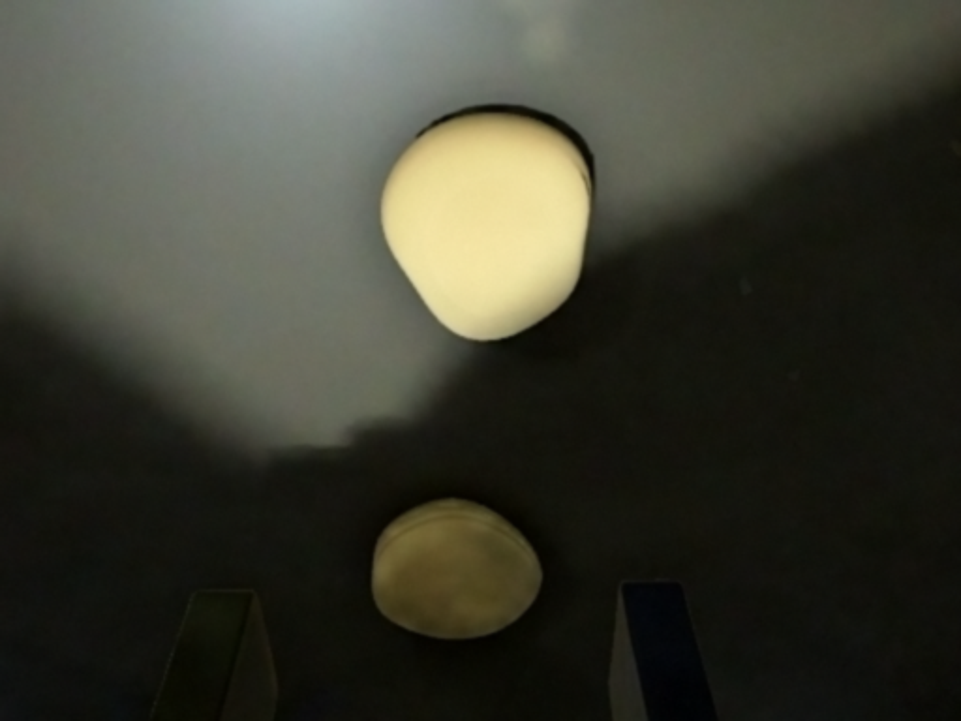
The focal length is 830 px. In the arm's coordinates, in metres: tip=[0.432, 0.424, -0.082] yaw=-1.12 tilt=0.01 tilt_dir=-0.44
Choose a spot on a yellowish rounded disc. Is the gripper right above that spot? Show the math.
Yellowish rounded disc: pixel (447, 549)
Where the gripper would land: (444, 568)
Error right in the picture ~ 0.000 m
Error up in the picture ~ 0.003 m
Picture right, in the arm's axes = (cos(yaw), sin(yaw)) = (cos(-1.12), sin(-1.12)) = (0.436, -0.900)
Picture up, in the arm's axes = (-sin(yaw), cos(yaw)) = (0.900, 0.436)
Move = error right * picture right + error up * picture up = 0.000 * (0.436, -0.900) + 0.003 * (0.900, 0.436) = (0.003, 0.001) m
New position = tip + move = (0.432, 0.424) + (0.003, 0.001) = (0.435, 0.425) m
Length of the move = sqrt(0.003**2 + 0.001**2) = 0.003 m
Lined up (within 0.02 m)? 0.003 < 0.02, so yes
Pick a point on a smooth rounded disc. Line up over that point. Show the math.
Smooth rounded disc: pixel (443, 207)
Where the gripper would land: (444, 568)
Error right in the picture ~ 0.001 m
Error up in the picture ~ 0.053 m
Picture right, in the arm's axes = (cos(yaw), sin(yaw)) = (cos(-1.12), sin(-1.12)) = (0.436, -0.900)
Picture up, in the arm's axes = (-sin(yaw), cos(yaw)) = (0.900, 0.436)
Move = error right * picture right + error up * picture up = 0.001 * (0.436, -0.900) + 0.053 * (0.900, 0.436) = (0.048, 0.022) m
New position = tip + move = (0.432, 0.424) + (0.048, 0.022) = (0.480, 0.446) m
Length of the move = sqrt(0.048**2 + 0.022**2) = 0.053 m
Lined up to begin with (within 0.02 m)? 0.053 >= 0.02, so no
